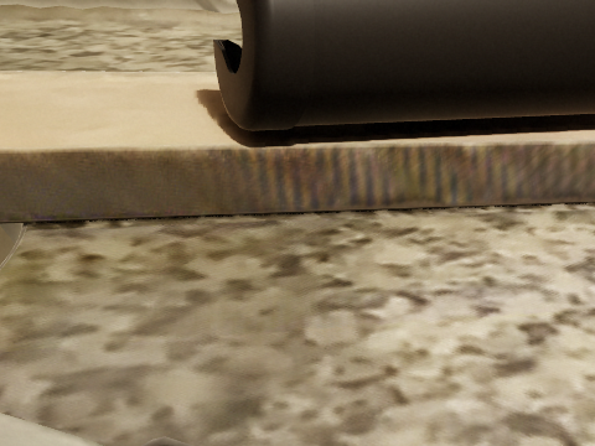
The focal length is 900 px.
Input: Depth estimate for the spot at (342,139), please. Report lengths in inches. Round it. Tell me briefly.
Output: Somewhere near 10 in.
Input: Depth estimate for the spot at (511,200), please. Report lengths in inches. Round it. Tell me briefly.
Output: Somewhere near 11 in.
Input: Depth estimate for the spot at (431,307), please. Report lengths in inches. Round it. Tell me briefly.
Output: Somewhere near 9 in.
